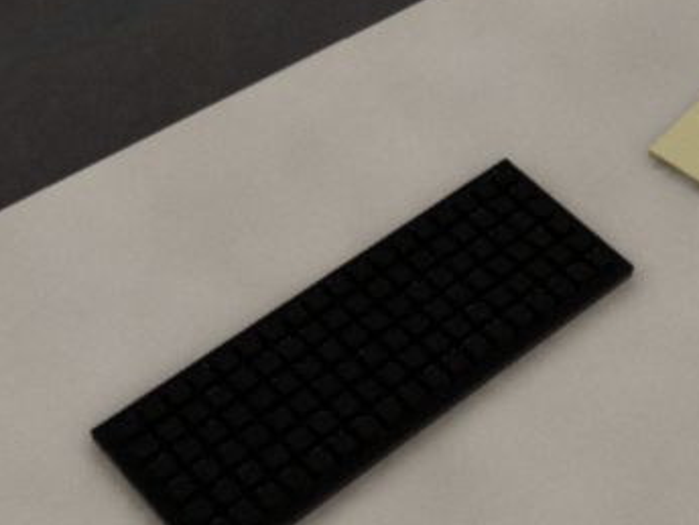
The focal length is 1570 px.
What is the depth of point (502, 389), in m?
1.026
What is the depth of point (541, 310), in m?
1.042
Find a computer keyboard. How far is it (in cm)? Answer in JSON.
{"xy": [212, 489], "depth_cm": 95.1}
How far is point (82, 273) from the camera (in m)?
1.078
